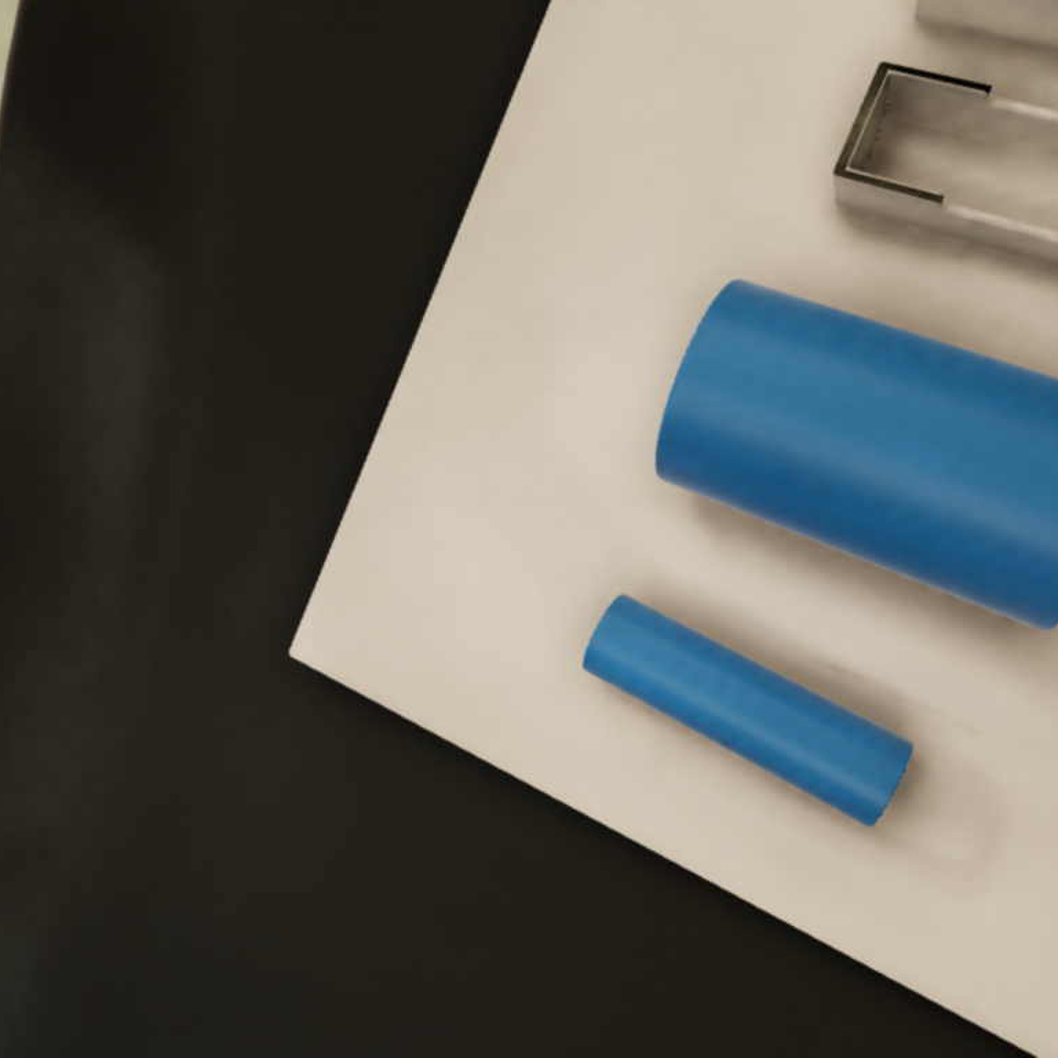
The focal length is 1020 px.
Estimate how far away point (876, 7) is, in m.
0.167
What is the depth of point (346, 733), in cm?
20.0
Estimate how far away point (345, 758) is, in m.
0.200
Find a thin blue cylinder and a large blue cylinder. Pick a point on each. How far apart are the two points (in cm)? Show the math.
Thin blue cylinder: pixel (867, 769), depth ≈ 14.7 cm
Large blue cylinder: pixel (949, 440), depth ≈ 12.9 cm
Difference across the image ≈ 4.6 cm
Depth difference = 14.7 − 12.9 = 1.8 cm
Straight-line distance = √(difference across the image² + depth difference²) = √(4.6² + 1.8²) = 4.9 cm
